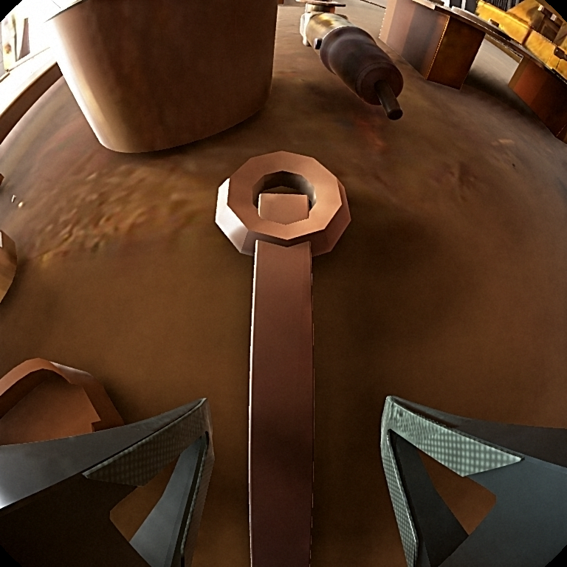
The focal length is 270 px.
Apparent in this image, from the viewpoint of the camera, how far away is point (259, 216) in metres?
0.124

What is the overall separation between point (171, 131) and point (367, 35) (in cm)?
20.8

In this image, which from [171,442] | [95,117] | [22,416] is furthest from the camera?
[95,117]

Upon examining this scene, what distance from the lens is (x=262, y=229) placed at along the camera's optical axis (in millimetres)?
118

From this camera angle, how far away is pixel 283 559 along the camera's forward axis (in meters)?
0.068

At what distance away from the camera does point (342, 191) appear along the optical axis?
0.134 meters

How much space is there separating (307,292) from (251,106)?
0.160 m

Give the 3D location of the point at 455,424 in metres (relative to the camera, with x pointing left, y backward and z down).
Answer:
(-0.039, -0.045, 0.032)

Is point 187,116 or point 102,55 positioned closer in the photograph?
point 102,55

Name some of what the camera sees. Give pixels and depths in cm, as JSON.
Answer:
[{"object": "spanner", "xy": [274, 316], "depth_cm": 10.6}, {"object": "angle grinder", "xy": [341, 53], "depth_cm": 16.6}]

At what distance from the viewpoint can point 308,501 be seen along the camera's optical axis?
0.079 meters

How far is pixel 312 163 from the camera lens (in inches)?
5.31

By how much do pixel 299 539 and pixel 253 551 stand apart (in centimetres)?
2.0

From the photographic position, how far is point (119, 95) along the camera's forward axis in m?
0.116

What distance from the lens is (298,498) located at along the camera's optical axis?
8.0cm

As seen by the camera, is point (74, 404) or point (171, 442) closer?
point (171, 442)

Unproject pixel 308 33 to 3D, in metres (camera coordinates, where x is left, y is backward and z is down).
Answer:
(-0.030, -0.221, -0.305)

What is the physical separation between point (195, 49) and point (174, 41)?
0.55 inches
